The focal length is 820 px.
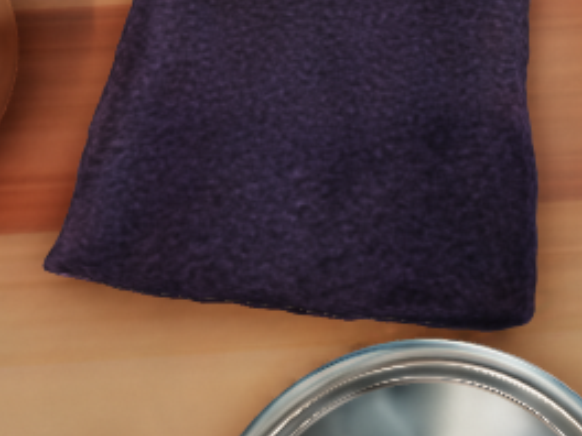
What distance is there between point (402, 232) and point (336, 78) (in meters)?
0.041

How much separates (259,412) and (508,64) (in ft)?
0.309

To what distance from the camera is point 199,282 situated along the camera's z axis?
0.179 meters

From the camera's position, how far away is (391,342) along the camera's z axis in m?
0.177

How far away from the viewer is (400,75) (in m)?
0.188

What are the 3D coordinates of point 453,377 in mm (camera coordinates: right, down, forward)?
(35, 34, 175)

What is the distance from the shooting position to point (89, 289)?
195mm

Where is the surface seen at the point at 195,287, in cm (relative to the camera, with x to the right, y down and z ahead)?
(-1.9, 1.4, 18.0)

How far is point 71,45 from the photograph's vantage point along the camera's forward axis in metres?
0.215

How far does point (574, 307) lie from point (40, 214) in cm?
12.4

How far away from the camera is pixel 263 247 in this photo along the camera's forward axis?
0.591 feet

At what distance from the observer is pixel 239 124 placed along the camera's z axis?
0.191 metres

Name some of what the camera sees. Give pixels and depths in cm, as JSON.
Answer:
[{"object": "purple cloth", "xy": [360, 175], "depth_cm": 18.2}]

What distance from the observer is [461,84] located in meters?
0.184

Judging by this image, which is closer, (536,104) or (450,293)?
(450,293)

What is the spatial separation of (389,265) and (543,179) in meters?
0.044
